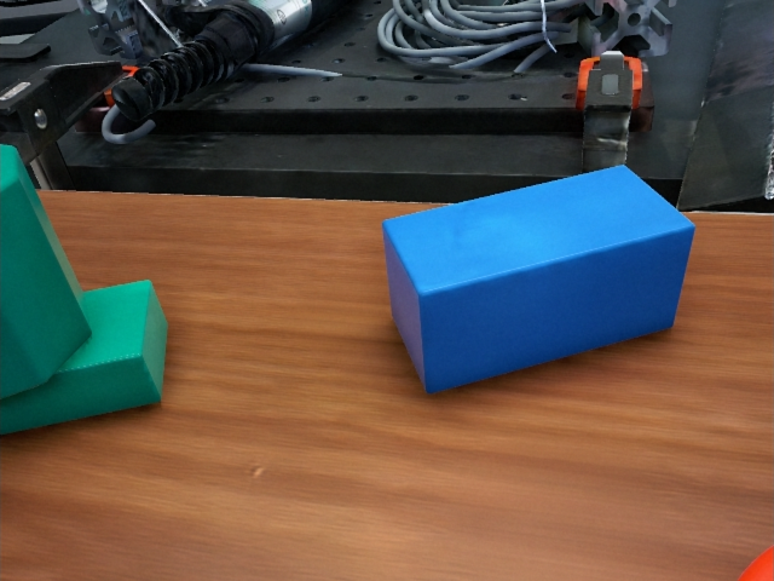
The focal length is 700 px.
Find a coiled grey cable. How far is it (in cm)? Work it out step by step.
Position in the image: (533, 32)
Opposite edges: (483, 6), (483, 64)
Size in the image = 64 − 6 = 58 px
True size ≈ 3.1 cm
Depth = focal length × true size ÷ size in the image = 700 × 3.1 ÷ 58 = 37.4 cm
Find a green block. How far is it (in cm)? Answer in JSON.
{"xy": [128, 377], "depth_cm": 15.1}
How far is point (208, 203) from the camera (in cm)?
22.6
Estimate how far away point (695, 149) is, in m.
0.291
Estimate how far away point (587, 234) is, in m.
0.143
